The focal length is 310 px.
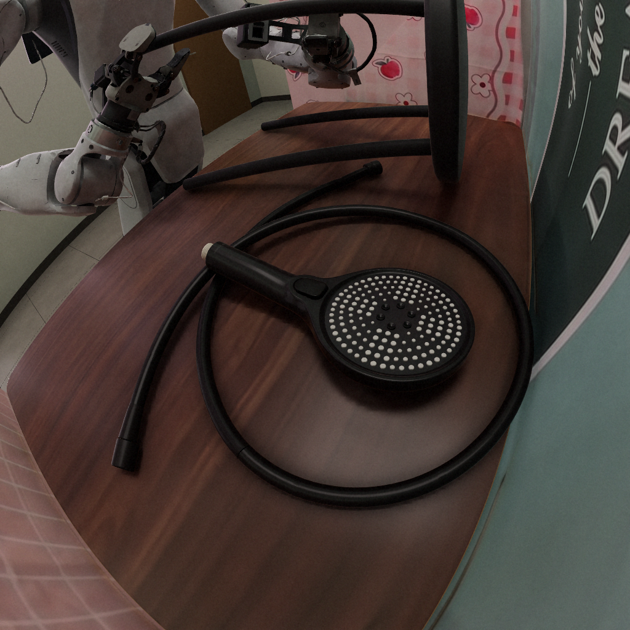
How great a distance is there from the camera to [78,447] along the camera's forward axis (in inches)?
9.26

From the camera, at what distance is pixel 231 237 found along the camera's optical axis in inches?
15.24

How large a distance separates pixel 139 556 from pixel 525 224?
54.0 cm

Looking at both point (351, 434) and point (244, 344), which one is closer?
point (351, 434)

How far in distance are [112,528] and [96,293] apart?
327 millimetres

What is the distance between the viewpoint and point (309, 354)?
0.26 m

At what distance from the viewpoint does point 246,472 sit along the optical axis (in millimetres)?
210

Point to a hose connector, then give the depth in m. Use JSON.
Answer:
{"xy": [122, 459], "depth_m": 0.204}

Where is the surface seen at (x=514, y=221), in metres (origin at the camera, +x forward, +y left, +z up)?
(0.326, -0.255, 0.119)

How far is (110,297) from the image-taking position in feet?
1.20

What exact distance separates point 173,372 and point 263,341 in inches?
3.76

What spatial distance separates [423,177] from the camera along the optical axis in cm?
40.9

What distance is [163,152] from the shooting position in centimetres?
54.3

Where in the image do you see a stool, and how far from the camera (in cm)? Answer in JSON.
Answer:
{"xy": [453, 91], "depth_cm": 20.2}

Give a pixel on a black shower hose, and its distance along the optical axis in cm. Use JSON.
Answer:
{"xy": [486, 442], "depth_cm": 18.0}

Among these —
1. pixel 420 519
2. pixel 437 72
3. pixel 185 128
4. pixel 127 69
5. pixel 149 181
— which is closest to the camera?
pixel 420 519

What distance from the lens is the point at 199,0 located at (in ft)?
1.37

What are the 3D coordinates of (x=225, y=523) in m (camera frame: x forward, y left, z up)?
(0.186, 0.066, -0.154)

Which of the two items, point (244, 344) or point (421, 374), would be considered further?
point (244, 344)

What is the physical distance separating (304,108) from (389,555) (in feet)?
3.01
